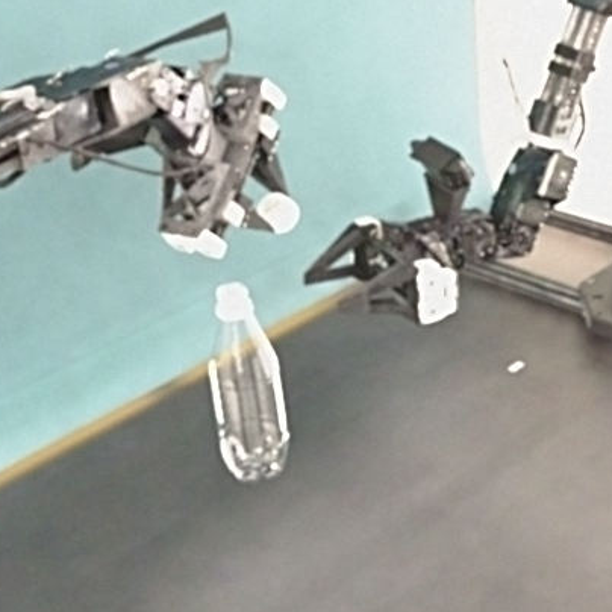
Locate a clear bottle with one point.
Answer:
(244, 405)

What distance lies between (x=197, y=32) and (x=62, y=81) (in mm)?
137

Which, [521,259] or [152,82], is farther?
[521,259]

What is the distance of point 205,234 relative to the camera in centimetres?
106.3

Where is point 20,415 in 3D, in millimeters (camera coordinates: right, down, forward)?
(-298, 115, 1392)

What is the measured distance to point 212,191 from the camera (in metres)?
1.053

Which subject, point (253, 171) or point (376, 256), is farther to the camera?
point (376, 256)

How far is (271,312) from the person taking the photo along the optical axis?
1591 mm

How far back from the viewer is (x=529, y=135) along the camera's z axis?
50.96 inches

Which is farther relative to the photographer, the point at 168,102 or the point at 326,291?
the point at 326,291

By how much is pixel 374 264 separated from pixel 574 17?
12.48 inches

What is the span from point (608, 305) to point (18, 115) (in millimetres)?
798

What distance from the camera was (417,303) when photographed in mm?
1236

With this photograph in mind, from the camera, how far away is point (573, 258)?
65.90 inches

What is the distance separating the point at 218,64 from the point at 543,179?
42.5 centimetres

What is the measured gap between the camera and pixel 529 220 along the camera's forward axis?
131.4 cm

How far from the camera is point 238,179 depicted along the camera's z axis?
1.064m

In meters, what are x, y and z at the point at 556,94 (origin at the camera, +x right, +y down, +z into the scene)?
(0.249, -0.211, 1.289)
